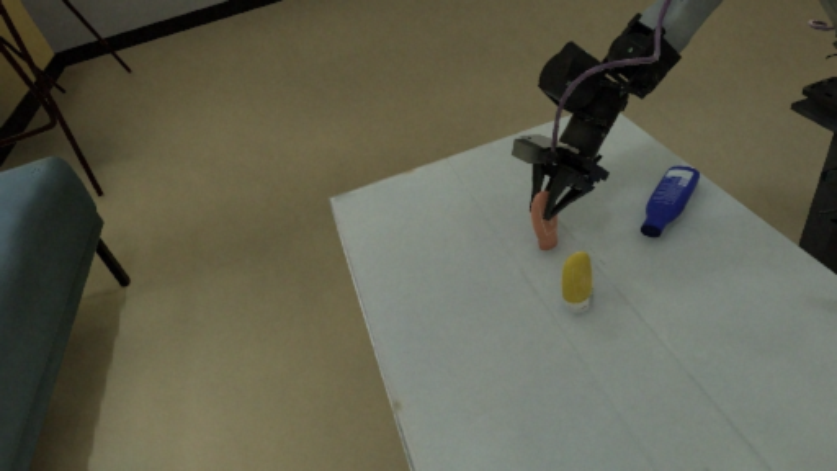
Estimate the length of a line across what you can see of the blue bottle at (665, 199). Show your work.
Real size: about 4.9 cm
Edge pixels: (654, 193), (683, 209)
Size in pixels = sqrt((683 - 654)^2 + (209 - 193)^2) = 33 px
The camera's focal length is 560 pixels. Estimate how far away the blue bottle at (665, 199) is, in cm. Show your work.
Distance from the camera = focal length * real size / size in pixels = 560 * 4.9 / 33 = 83.2 cm
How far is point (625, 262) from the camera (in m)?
0.818
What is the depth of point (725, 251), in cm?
79.5
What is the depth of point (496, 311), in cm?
79.9
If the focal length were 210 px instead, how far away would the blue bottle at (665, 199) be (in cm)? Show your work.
Distance from the camera = focal length * real size / size in pixels = 210 * 4.9 / 33 = 31.2 cm
